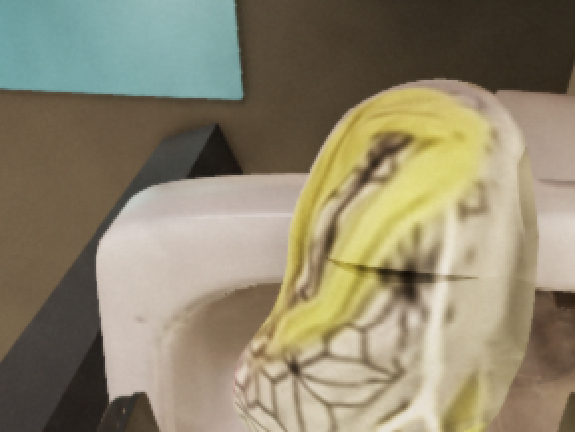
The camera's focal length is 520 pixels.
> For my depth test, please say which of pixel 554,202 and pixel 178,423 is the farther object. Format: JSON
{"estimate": "pixel 178,423"}
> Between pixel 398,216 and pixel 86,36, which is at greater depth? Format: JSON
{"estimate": "pixel 86,36"}
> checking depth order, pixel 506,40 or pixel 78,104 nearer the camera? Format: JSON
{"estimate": "pixel 506,40"}
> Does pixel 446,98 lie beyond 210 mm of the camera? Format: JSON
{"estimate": false}
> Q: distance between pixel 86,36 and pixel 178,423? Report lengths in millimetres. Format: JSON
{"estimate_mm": 848}
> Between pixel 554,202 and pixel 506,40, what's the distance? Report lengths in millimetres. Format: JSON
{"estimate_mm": 791}
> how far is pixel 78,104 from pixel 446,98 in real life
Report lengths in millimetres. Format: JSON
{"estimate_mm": 1008}
